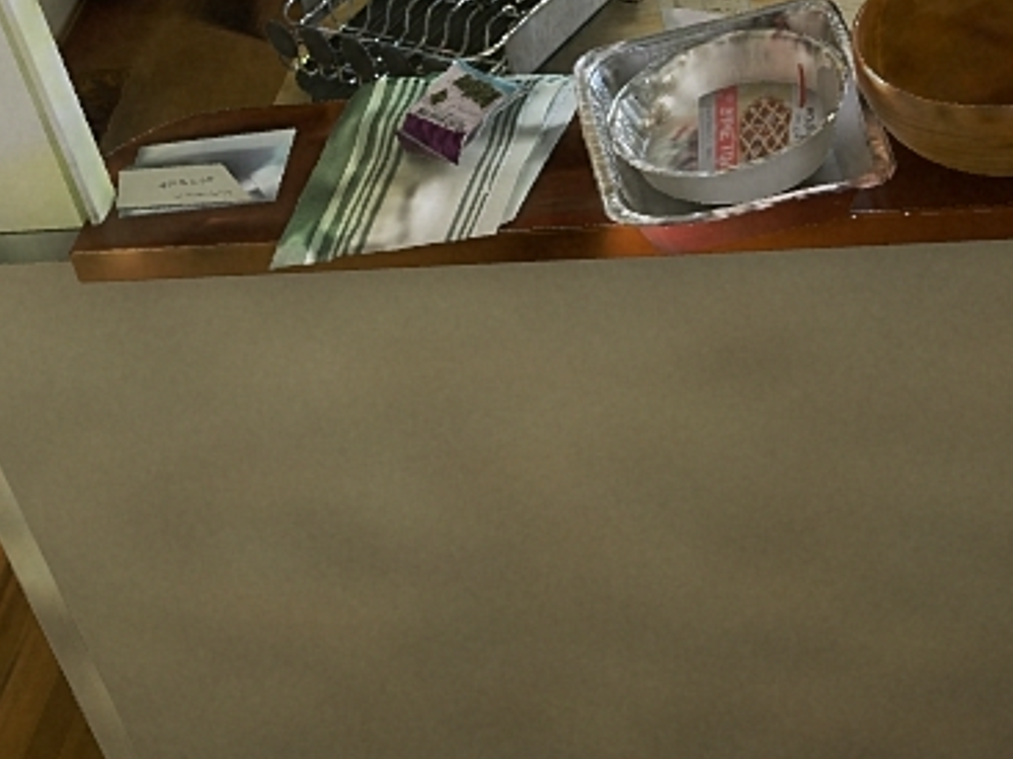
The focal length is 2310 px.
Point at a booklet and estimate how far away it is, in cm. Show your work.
Pixel: (258, 158)
Edges: (119, 184), (286, 164)
Span in pixels = √((286 - 119)² + (184 - 164)²) = 168 px
Actual span ≈ 18.5 cm
Depth = focal length × actual span / span in pixels = 2310 × 18.5 / 168 = 254.4 cm
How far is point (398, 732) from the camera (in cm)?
288.7
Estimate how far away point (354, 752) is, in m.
2.94
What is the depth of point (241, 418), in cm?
257.0
